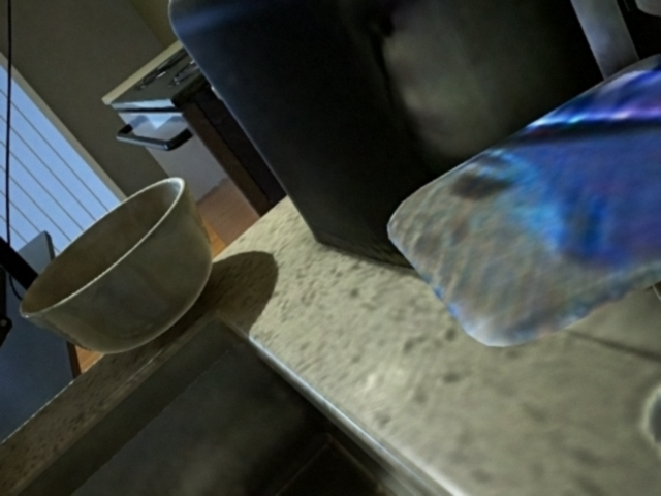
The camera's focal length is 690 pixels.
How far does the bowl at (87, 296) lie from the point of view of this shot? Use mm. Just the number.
461
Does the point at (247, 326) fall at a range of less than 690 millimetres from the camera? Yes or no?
yes
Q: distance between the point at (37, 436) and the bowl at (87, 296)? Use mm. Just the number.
139
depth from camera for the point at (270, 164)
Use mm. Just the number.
467
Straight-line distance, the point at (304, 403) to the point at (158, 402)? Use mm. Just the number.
117
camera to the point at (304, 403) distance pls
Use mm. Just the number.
562
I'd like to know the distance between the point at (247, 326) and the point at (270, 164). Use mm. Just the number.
110
